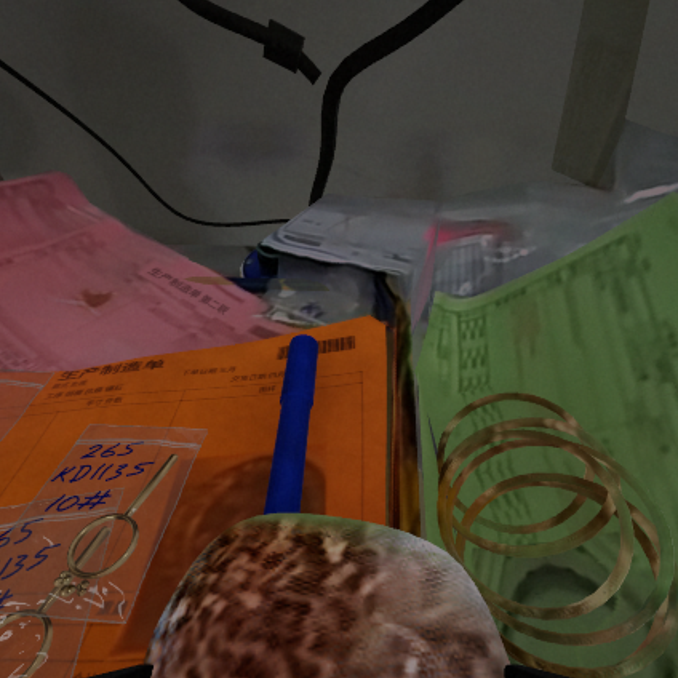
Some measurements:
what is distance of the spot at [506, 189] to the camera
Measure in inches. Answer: ~11.7 inches
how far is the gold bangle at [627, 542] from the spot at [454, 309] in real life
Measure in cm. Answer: ~14.6 centimetres
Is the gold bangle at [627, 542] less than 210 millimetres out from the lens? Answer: yes
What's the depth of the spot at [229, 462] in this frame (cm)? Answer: ~13.4 centimetres
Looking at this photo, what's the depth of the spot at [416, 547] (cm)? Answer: ~7.7 centimetres
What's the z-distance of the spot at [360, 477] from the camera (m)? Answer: ~0.126 metres
